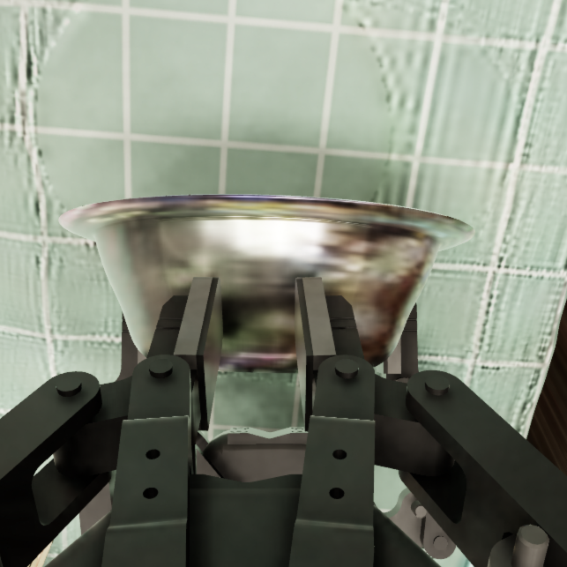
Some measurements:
front-most of the spot at pixel [362, 97], the spot at pixel [293, 253] ... spot at pixel [293, 253]
the spot at pixel [543, 545] camera depth (centimetres) ... 12.1
the spot at pixel [555, 406] depth estimate (centimetres) ... 84.7
distance from camera to the spot at pixel [81, 295] (centimetres) ... 32.9
estimated depth of the spot at pixel [438, 237] (centimetres) ... 22.8
lens-to-spot at pixel [227, 190] distance (centimetres) ... 30.9
